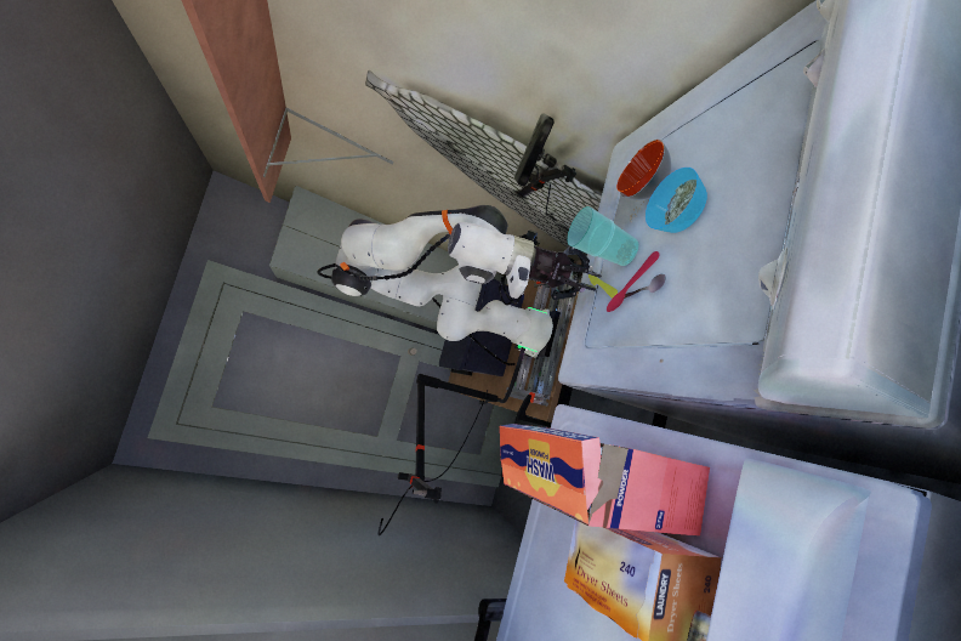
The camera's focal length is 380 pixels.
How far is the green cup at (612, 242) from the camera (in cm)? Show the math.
Physical size ≈ 15.9 cm
Edges: (571, 222), (635, 254)
Size in pixels = √((635 − 571)² + (254 − 222)²) = 72 px
Distance = focal length × physical size / size in pixels = 380 × 15.9 / 72 = 83.9 cm
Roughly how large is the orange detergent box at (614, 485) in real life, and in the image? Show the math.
Physical size ≈ 31.3 cm
Edges: (502, 464), (704, 502)
Size in pixels = √((704 − 502)² + (502 − 464)²) = 206 px
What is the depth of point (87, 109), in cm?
112.3
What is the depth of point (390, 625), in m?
1.326
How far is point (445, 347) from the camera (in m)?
1.836
